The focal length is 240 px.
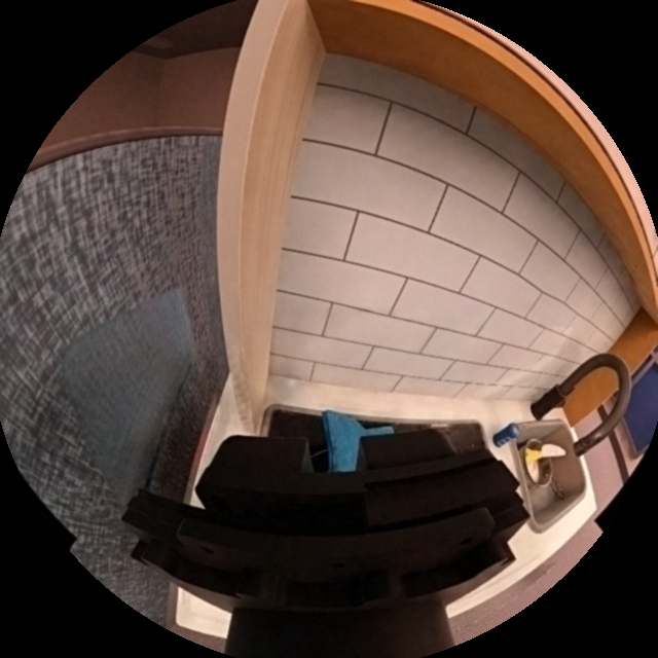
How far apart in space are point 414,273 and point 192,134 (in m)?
0.25

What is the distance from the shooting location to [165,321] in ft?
0.70

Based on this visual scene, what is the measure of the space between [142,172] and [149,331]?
0.15 metres

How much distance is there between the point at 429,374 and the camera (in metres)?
0.25

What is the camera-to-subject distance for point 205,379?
1.208 feet

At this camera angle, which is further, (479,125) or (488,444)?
(488,444)

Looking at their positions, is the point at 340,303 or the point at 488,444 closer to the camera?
the point at 340,303

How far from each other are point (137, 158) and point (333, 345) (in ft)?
0.77

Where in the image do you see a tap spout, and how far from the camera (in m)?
(588, 364), 0.196 m

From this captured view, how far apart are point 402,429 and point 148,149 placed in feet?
1.16

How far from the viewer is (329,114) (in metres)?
0.09

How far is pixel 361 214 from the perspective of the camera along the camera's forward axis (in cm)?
13.5

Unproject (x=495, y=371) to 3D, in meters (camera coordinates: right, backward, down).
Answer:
(0.212, -0.245, 0.054)

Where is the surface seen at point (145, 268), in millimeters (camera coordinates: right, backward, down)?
(-163, -160, -54)

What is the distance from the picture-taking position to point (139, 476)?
15.7 cm

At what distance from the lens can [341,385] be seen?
0.856 ft

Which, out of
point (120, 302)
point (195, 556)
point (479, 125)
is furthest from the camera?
point (120, 302)

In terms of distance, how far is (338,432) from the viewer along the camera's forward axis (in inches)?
6.48
